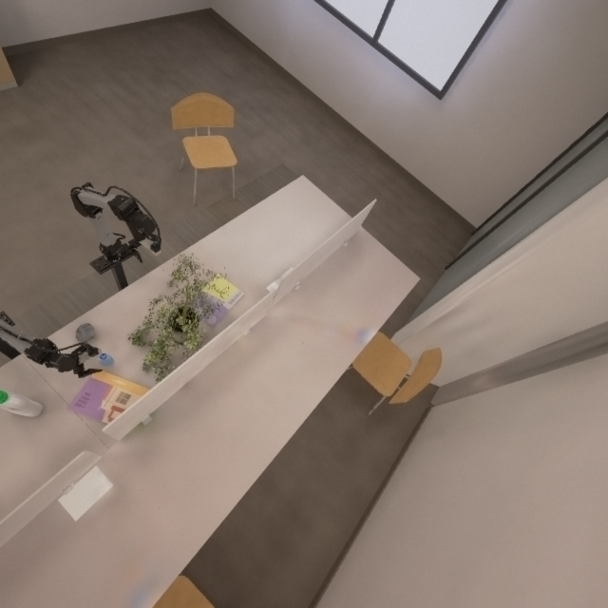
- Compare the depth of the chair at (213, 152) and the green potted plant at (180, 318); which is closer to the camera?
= green potted plant
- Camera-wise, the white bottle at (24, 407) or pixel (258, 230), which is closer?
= white bottle at (24, 407)
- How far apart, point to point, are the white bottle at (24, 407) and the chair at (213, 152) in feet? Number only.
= 7.4
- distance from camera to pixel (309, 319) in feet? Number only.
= 6.5
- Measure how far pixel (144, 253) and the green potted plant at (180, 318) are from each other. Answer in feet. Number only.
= 5.0
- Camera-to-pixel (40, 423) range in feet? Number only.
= 4.6
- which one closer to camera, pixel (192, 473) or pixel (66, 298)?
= pixel (192, 473)
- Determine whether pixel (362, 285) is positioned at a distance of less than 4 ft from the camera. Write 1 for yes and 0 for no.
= 0
